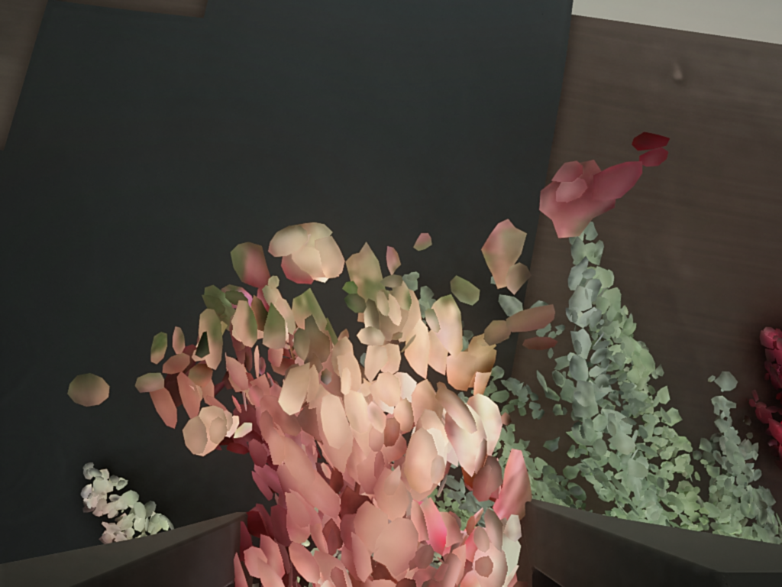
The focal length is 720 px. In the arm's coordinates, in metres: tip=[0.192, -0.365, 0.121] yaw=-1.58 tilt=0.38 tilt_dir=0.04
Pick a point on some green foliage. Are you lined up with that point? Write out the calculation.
Green foliage: at (584, 400)
Going straight down, the gripper lands at: (396, 490)
Error right in the image ≈ 0.054 m
Error up in the image ≈ 0.029 m
Image right, in the arm's axes = (cos(yaw), sin(yaw)) = (cos(-1.58), sin(-1.58)) = (-0.009, -1.000)
Image up, in the arm's axes = (-sin(yaw), cos(yaw)) = (1.000, -0.009)
Move = error right × image right + error up × image up = 0.054 × (-0.009, -1.000) + 0.029 × (1.000, -0.009) = (0.029, -0.054) m
New position = tip + move = (0.192, -0.365) + (0.029, -0.054) = (0.221, -0.419) m
Length of the move = √(0.029² + (-0.054)²) = 0.061 m
Lined up (within 0.02 m)? 0.061 ≥ 0.02, so no
